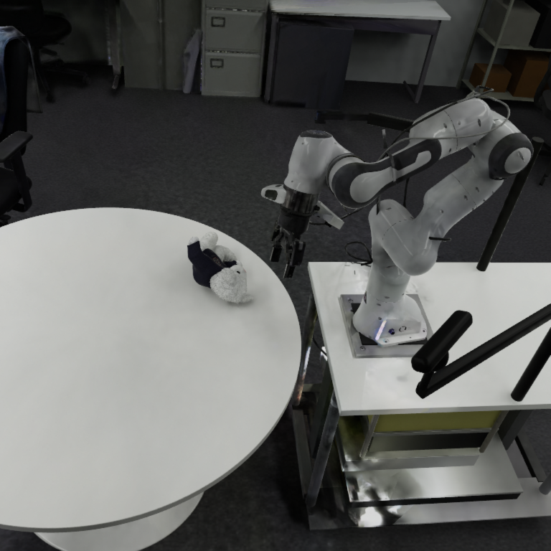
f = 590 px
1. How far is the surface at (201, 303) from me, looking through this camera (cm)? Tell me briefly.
That's 183 cm.
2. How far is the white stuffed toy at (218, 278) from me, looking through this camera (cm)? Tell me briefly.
Its depth is about 177 cm.
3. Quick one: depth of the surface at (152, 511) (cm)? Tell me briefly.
It's roughly 132 cm from the lens.
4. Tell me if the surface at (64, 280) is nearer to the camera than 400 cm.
Yes.
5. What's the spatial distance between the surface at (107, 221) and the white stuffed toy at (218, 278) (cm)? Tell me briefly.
It comes to 57 cm.
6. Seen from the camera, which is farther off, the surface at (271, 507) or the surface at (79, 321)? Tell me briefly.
The more distant is the surface at (271, 507).
